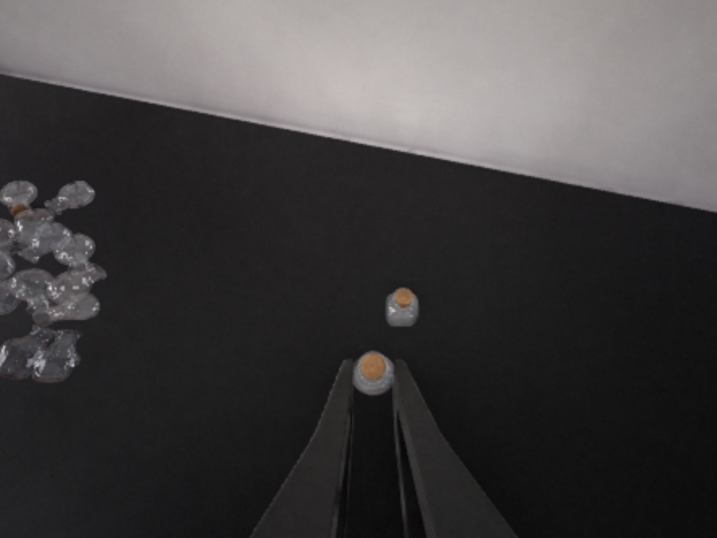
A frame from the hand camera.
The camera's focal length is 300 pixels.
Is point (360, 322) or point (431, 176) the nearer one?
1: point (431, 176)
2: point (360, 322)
2

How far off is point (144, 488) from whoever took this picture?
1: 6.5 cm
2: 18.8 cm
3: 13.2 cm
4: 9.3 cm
3

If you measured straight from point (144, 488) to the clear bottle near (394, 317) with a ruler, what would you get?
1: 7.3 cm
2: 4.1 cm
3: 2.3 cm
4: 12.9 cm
4

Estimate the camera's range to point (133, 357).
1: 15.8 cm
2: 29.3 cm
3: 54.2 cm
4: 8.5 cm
1

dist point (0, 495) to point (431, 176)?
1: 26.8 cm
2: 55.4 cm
1

